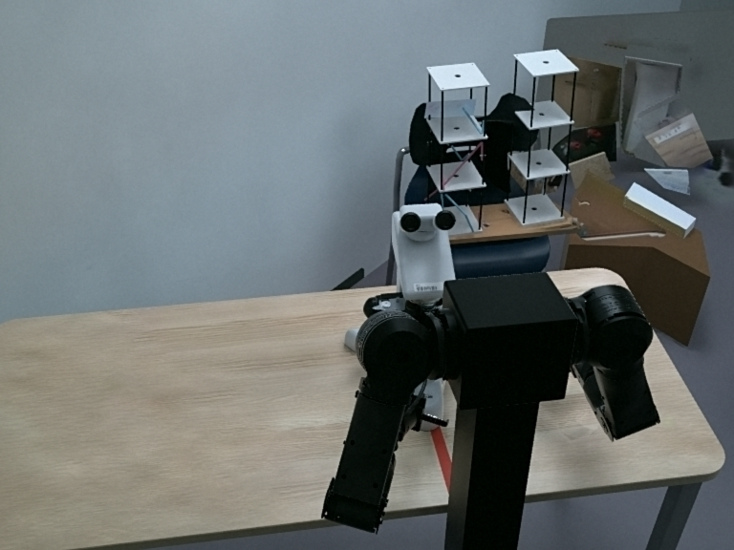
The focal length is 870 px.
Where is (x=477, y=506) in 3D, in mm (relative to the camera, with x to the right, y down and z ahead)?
(164, 345, 1289)

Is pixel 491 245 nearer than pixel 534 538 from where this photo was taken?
No

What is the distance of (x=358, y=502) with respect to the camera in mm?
1151

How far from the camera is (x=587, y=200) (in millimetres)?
3020

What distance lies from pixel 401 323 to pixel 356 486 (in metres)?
0.225

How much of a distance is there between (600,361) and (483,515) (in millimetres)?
308

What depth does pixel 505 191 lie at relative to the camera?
2802 mm

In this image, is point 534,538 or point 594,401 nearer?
point 594,401

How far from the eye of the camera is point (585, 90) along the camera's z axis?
10.858ft

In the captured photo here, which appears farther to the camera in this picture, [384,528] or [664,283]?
[664,283]

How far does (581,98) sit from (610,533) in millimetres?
1705

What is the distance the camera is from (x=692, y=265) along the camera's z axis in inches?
107.87

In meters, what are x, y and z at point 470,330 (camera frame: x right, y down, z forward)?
(0.131, 0.070, 1.092)

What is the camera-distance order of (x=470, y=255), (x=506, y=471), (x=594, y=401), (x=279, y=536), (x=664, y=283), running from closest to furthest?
(x=506, y=471) → (x=594, y=401) → (x=279, y=536) → (x=470, y=255) → (x=664, y=283)

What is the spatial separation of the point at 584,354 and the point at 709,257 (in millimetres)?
2347

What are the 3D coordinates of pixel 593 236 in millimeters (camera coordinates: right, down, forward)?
(748, -128, 2859)

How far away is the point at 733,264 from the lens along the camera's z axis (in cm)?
324.6

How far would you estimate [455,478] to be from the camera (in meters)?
1.343

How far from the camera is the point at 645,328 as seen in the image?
116.3 centimetres

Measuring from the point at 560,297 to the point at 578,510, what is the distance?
142.0cm

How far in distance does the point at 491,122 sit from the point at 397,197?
0.377 m

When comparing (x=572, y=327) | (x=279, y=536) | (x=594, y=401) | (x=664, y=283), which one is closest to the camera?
(x=572, y=327)

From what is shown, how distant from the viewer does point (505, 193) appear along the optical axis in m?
2.813
